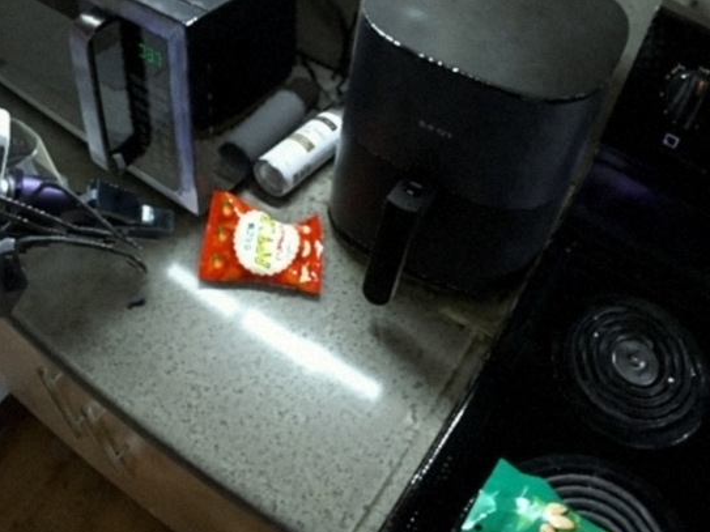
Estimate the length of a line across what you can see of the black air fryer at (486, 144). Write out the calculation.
Real size: about 24.3 cm
Edges: (347, 89), (573, 178)
Apparent size = sqrt((573 - 347)^2 + (178 - 89)^2) = 243 px
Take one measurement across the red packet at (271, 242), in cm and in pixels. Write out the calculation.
Real size: about 13.2 cm
Edges: (205, 234), (321, 248)
Apparent size = sqrt((321 - 205)^2 + (248 - 234)^2) = 117 px
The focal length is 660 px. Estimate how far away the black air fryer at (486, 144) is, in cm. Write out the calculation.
Depth = focal length * real size / apparent size = 660 * 24.3 / 243 = 66.0 cm
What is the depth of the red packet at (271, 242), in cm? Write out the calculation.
Depth = focal length * real size / apparent size = 660 * 13.2 / 117 = 74.5 cm
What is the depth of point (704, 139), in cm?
64.2
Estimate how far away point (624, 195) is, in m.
0.75
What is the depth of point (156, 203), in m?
0.77
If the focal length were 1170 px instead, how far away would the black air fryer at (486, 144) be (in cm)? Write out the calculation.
Depth = focal length * real size / apparent size = 1170 * 24.3 / 243 = 117.0 cm
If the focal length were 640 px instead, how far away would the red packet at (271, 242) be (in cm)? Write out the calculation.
Depth = focal length * real size / apparent size = 640 * 13.2 / 117 = 72.2 cm
